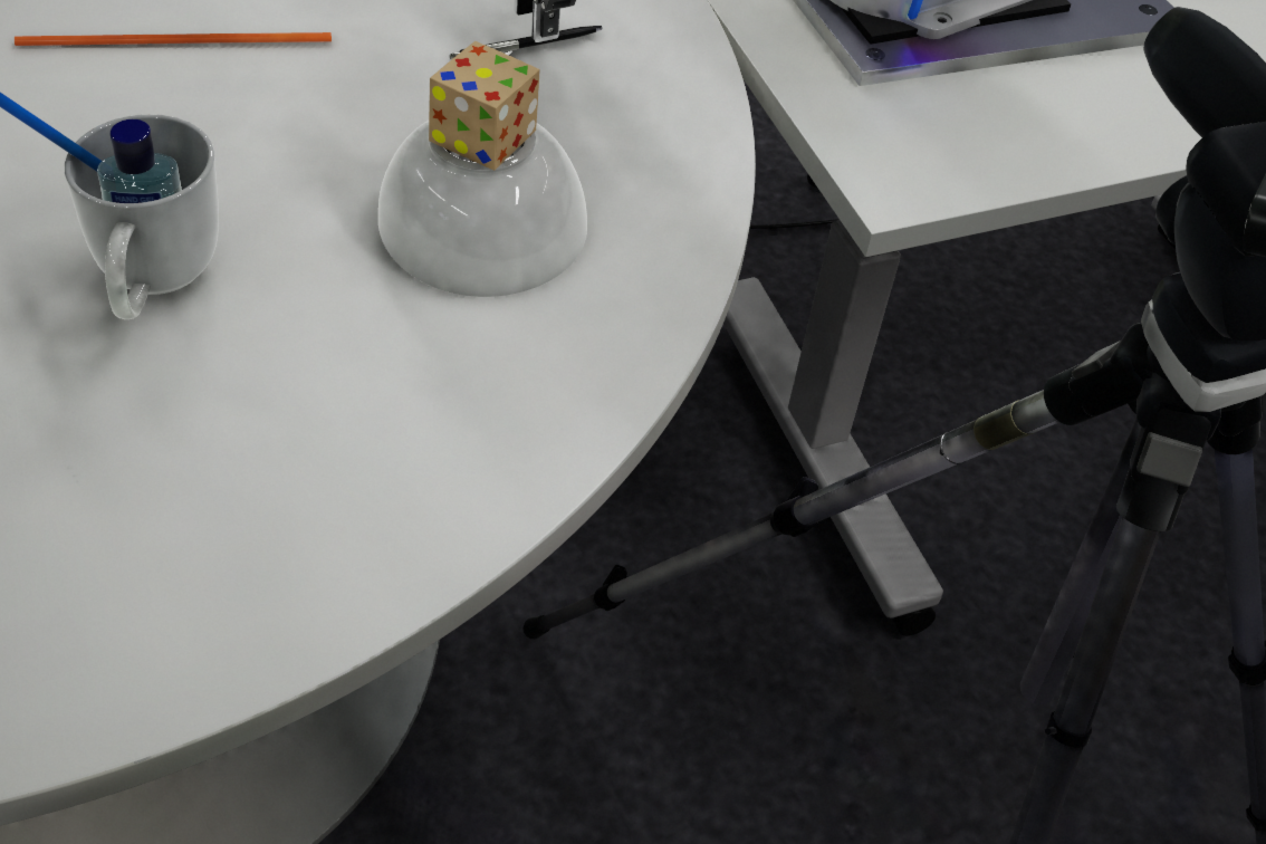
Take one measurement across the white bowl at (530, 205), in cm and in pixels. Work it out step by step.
Actual size: about 14.6 cm
Edge pixels: (378, 206), (586, 212)
Size in pixels = sqrt((586 - 378)^2 + (212 - 206)^2) = 208 px
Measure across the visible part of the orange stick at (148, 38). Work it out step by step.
Actual size: about 25.0 cm
Edge pixels: (14, 40), (331, 36)
Size in pixels = sqrt((331 - 14)^2 + (40 - 36)^2) = 317 px
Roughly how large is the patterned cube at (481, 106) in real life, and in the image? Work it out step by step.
Actual size: about 7.5 cm
Edge pixels: (460, 154), (505, 53)
Size in pixels = sqrt((505 - 460)^2 + (154 - 53)^2) = 111 px
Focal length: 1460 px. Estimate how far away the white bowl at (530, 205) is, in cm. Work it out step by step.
Distance = focal length * actual size / size in pixels = 1460 * 14.6 / 208 = 102.5 cm
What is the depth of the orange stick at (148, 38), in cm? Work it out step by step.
Distance = focal length * actual size / size in pixels = 1460 * 25.0 / 317 = 115.1 cm
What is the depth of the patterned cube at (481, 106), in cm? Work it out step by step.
Distance = focal length * actual size / size in pixels = 1460 * 7.5 / 111 = 98.6 cm
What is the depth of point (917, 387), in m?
1.965
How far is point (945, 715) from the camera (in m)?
1.610
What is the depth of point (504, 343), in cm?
97.6
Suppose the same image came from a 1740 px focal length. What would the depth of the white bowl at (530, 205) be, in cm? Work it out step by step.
Distance = focal length * actual size / size in pixels = 1740 * 14.6 / 208 = 122.1 cm
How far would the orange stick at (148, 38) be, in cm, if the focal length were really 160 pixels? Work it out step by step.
Distance = focal length * actual size / size in pixels = 160 * 25.0 / 317 = 12.6 cm
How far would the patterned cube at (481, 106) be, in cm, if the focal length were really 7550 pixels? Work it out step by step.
Distance = focal length * actual size / size in pixels = 7550 * 7.5 / 111 = 510.1 cm
